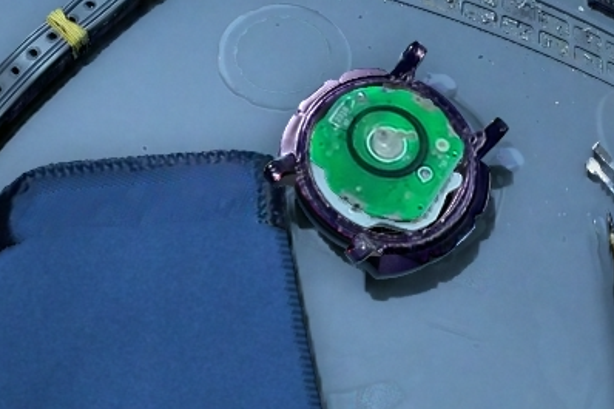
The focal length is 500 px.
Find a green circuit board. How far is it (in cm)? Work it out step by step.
Pixel: (408, 136)
Endpoints: (328, 112), (442, 185)
Size in the image = sqrt((442 - 328)^2 + (185 - 112)^2) = 135 px
True size: about 3.3 cm
Depth = focal length * true size / size in the image = 500 * 3.3 / 135 = 12.2 cm
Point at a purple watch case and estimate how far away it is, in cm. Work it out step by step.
Pixel: (475, 178)
Endpoints: (318, 88), (471, 232)
Size in the image = sqrt((471 - 318)^2 + (232 - 88)^2) = 210 px
True size: about 5.4 cm
Depth = focal length * true size / size in the image = 500 * 5.4 / 210 = 12.9 cm
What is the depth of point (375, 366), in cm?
12.3
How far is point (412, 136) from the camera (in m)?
0.12
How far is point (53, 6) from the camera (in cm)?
15.2
